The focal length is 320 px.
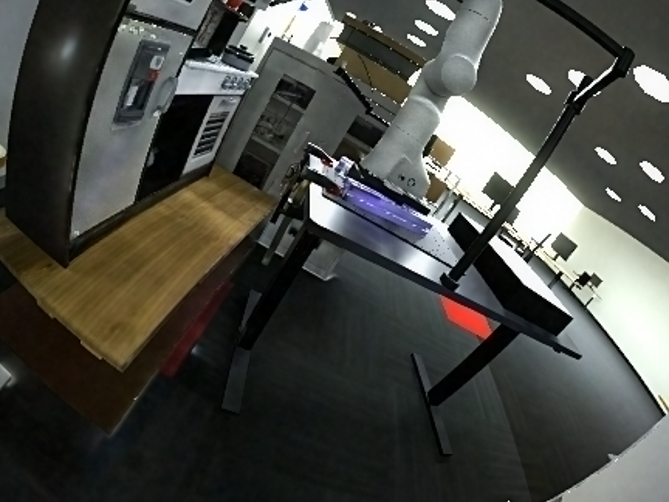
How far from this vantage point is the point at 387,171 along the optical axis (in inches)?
31.01

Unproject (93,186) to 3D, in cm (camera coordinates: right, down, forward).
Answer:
(-55.3, -14.2, 58.4)

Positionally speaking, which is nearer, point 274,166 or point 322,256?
point 274,166

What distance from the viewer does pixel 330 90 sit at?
1455mm

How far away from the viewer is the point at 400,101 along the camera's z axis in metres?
1.462

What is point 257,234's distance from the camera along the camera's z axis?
72.09 inches

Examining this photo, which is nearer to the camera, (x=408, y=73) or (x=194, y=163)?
(x=194, y=163)

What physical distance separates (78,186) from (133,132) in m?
0.196

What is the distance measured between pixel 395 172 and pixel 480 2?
1.725ft

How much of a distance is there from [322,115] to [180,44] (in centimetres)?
99.7

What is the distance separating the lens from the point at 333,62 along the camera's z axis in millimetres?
1447

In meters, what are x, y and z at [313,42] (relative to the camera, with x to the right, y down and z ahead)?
(-0.103, -1.051, 1.388)

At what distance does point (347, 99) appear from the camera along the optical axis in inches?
57.83

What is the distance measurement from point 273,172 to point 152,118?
39.36 inches

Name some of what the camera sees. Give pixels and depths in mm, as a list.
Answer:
- fridge door (113, 161): 616 mm
- oven door (205, 146): 1189 mm
- brown box (389, 41): 1327 mm

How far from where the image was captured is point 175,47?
1.892 ft

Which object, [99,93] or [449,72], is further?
[449,72]

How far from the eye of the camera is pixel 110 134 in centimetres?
54.8
